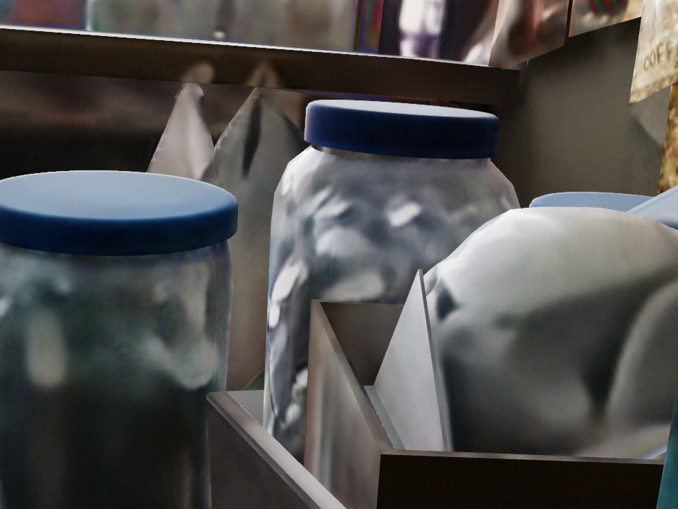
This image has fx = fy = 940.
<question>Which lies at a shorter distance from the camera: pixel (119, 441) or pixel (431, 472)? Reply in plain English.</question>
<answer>Pixel (431, 472) is closer to the camera.</answer>
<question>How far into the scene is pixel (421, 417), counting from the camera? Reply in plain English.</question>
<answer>Close to 0.292 meters.</answer>
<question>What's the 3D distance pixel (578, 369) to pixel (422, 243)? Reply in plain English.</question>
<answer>Approximately 0.121 meters.</answer>
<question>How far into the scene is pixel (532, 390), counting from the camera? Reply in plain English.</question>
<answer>Close to 0.283 meters.</answer>
